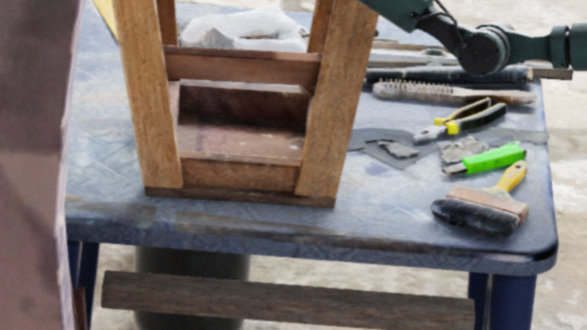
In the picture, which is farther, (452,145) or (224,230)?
(452,145)

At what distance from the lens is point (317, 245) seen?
4.197 metres

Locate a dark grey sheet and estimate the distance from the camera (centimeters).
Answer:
(357,138), 447.2 centimeters

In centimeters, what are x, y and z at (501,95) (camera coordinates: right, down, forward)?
(32.4, -10.9, 460.4)

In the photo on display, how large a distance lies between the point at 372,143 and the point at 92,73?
1.539 ft

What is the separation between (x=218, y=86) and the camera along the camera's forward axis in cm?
445.1

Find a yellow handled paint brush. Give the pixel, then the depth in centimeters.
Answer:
[475,217], 422.3 centimeters

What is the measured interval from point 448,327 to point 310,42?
1.626ft

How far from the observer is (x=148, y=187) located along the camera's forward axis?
4.254 m

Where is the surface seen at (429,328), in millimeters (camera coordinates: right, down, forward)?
(196, 237, 4276)

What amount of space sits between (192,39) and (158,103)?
0.486 meters

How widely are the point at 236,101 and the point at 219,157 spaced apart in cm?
22.0

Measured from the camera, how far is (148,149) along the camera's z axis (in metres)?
4.208

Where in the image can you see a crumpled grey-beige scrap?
(455, 150)

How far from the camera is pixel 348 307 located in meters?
4.264

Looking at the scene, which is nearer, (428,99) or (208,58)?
(208,58)

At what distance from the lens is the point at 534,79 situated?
185.42 inches

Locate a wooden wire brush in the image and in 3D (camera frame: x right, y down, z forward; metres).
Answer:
(396, 88), at (0.160, -0.120, 4.609)

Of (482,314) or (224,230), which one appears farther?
(482,314)

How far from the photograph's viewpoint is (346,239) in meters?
4.197

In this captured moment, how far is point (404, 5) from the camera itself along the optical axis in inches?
152.23
